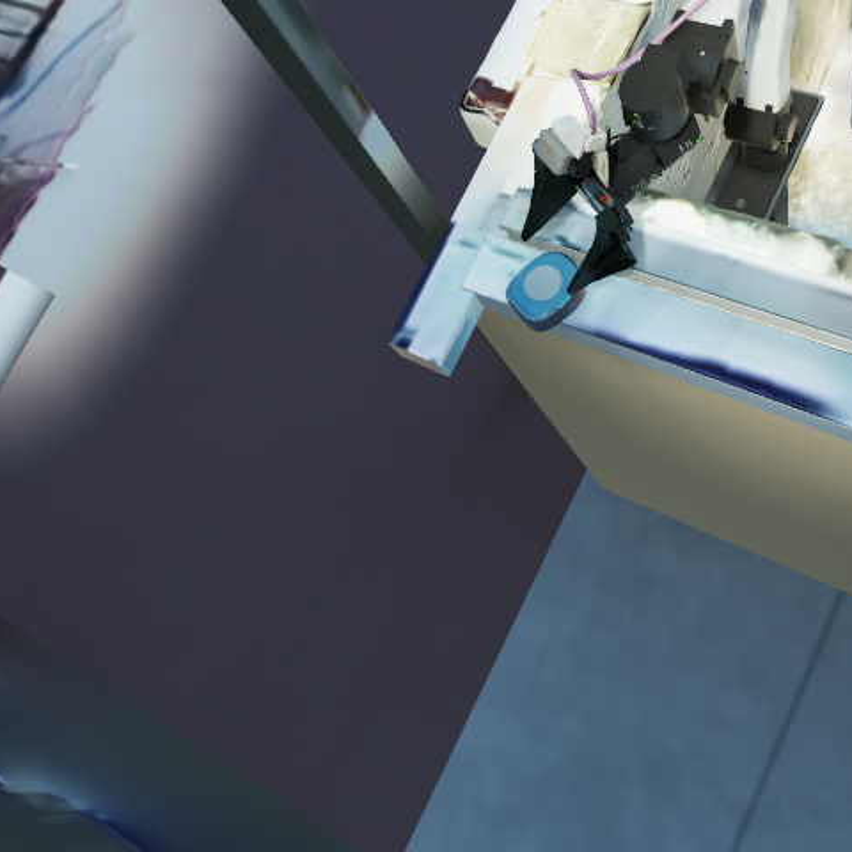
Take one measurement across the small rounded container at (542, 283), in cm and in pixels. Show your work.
Real span ≈ 7.4 cm
Edge pixels: (527, 264), (568, 315)
Apparent span = √((568 - 527)² + (315 - 264)²) = 65 px
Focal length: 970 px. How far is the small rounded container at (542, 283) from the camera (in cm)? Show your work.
Distance from the camera = focal length · real span / apparent span = 970 · 7.4 / 65 = 110.4 cm
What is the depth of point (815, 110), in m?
1.397
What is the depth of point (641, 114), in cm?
90.8
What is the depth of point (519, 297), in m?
1.079
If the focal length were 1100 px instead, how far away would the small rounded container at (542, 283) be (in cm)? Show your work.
Distance from the camera = focal length · real span / apparent span = 1100 · 7.4 / 65 = 125.2 cm
